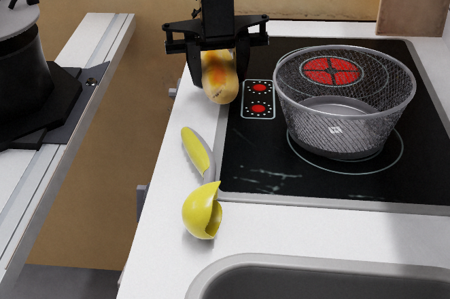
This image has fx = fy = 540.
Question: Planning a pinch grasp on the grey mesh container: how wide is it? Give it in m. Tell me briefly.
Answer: Around 0.101 m across.

